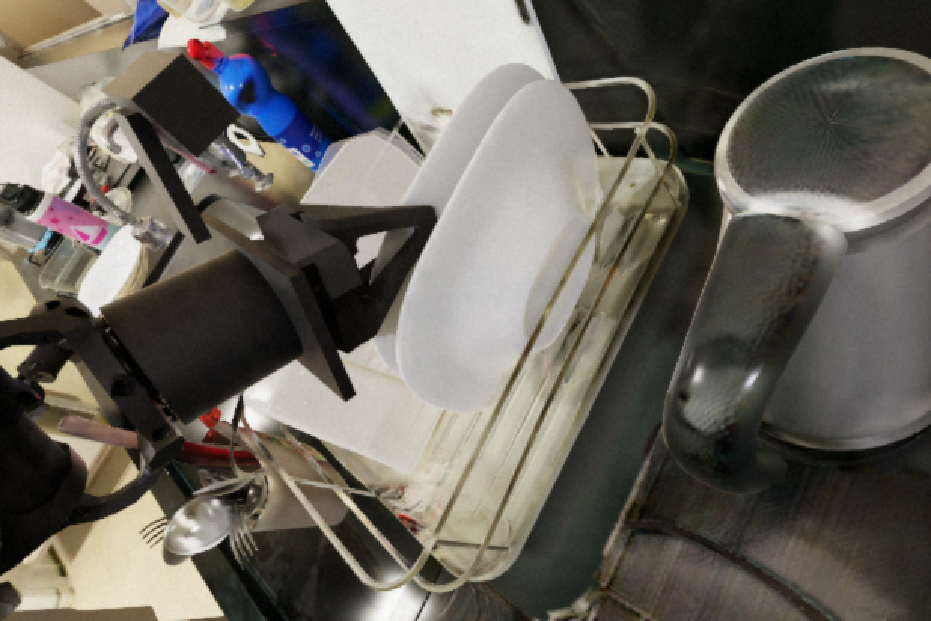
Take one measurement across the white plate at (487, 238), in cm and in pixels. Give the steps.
Real span ≈ 21.9 cm
Edges: (421, 399), (578, 102)
Apparent span = √((578 − 421)² + (399 − 102)²) = 336 px
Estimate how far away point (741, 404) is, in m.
0.167
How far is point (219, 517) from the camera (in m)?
0.392
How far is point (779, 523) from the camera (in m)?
0.336
